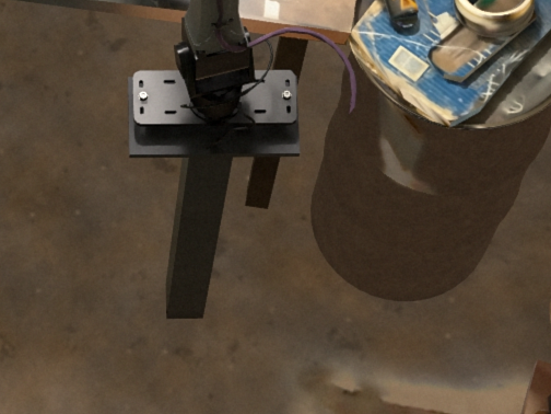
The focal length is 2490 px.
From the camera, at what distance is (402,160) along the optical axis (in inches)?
130.44

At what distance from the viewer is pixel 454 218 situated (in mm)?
3466

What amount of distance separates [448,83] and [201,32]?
1.296 feet

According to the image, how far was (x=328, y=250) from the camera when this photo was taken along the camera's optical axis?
3790 mm

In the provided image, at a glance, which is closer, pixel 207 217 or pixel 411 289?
pixel 207 217

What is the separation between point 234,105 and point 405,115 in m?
0.29

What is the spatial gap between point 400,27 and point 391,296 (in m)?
0.75

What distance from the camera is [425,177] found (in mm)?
3330

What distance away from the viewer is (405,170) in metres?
3.33

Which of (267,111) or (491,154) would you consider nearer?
(267,111)

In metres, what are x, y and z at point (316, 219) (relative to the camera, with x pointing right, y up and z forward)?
(0.062, -0.019, 3.796)

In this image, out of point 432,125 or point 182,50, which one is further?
point 432,125

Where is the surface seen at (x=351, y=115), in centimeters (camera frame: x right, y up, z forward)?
(10.3, 12.4, 337.0)

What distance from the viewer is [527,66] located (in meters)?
3.16

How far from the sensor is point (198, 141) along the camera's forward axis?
10.022 ft

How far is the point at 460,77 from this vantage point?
122.31 inches

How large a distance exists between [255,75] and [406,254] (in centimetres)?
64.0
